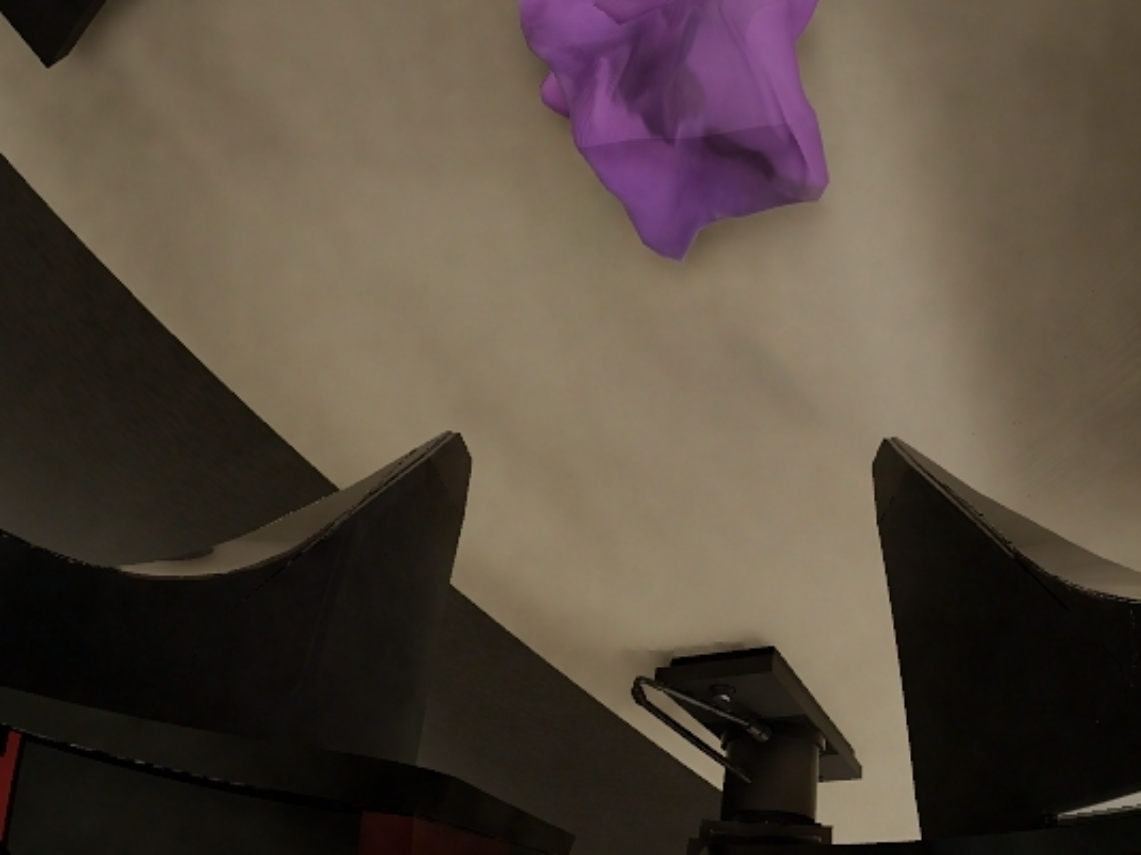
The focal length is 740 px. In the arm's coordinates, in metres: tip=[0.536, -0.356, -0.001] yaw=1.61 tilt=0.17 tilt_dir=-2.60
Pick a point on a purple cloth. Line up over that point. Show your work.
Purple cloth: at (660, 107)
Going straight down, the gripper lands at: (701, 218)
Gap right in the image ≈ -0.010 m
Gap up in the image ≈ 0.038 m
Image right, in the arm's axes = (cos(yaw), sin(yaw)) = (cos(1.61), sin(1.61)) = (-0.039, 0.999)
Image up, in the arm's axes = (-sin(yaw), cos(yaw)) = (-0.999, -0.039)
Move = gap right × image right + gap up × image up = -0.010 × (-0.039, 0.999) + 0.038 × (-0.999, -0.039) = (-0.038, -0.011) m
New position = tip + move = (0.536, -0.356) + (-0.038, -0.011) = (0.498, -0.367) m
Distance to move = √((-0.038)² + (-0.011)²) = 0.040 m
Lined up already (within 0.02 m)? 0.040 ≥ 0.02, so no
